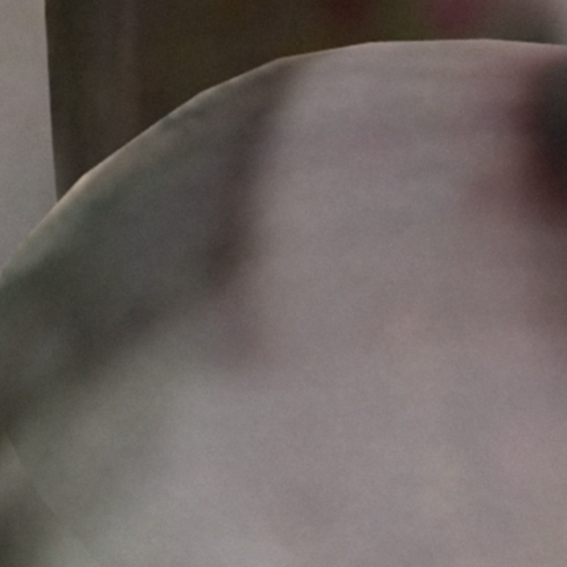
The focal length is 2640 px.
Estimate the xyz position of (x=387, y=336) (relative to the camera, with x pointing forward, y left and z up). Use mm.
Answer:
(311, -12, -6)

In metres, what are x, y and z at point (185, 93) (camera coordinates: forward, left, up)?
(0.474, 0.018, 0.034)

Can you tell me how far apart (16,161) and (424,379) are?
0.25 metres

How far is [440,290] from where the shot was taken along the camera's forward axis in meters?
0.31

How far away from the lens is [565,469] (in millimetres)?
301

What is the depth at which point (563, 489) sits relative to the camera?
0.985 feet

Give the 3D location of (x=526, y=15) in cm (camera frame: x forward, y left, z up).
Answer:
(46.1, -4.2, 4.7)

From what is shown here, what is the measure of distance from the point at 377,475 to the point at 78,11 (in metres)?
0.18

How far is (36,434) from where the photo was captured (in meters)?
0.33

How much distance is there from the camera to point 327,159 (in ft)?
1.10

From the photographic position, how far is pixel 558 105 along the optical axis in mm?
343

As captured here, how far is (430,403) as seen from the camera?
30.5 cm

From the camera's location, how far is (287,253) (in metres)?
0.32

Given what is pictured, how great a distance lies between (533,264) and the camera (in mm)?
317

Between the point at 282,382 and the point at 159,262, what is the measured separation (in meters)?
0.03

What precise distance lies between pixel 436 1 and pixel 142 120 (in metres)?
0.06

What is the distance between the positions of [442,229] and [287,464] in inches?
1.46

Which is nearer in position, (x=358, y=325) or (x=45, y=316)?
(x=358, y=325)
